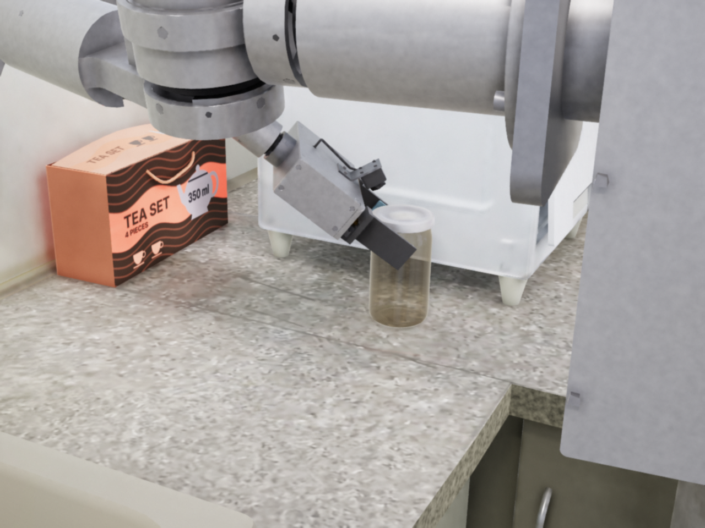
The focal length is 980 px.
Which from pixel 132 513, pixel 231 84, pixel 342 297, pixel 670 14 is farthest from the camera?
pixel 342 297

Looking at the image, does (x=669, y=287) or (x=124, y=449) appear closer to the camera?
(x=669, y=287)

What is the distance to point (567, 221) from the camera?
114.6 centimetres

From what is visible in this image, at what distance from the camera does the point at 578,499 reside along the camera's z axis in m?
1.015

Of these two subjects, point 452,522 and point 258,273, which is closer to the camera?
point 452,522

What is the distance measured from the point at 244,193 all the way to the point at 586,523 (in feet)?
2.443

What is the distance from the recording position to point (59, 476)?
80.0 cm

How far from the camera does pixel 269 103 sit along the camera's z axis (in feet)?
1.907

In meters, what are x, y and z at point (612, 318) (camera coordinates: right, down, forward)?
(0.122, 0.025, 0.460)

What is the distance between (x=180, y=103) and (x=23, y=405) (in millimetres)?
455

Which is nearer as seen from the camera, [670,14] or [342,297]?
[670,14]

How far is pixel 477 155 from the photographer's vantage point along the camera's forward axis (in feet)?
3.579

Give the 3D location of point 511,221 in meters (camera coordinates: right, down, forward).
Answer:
(0.177, -0.048, 1.096)

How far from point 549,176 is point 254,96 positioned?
0.184 m

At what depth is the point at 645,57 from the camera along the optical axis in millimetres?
415

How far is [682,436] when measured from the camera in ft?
1.538

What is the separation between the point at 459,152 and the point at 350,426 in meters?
0.366

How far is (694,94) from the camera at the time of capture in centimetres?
41.3

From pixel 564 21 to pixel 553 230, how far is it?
661 mm

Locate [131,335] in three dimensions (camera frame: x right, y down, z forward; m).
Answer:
(-0.235, 0.077, 1.046)

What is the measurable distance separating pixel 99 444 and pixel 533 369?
43.2 cm

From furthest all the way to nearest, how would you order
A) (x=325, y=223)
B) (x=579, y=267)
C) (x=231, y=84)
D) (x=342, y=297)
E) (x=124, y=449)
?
(x=579, y=267), (x=342, y=297), (x=325, y=223), (x=124, y=449), (x=231, y=84)

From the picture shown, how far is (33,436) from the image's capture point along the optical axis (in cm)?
85.7
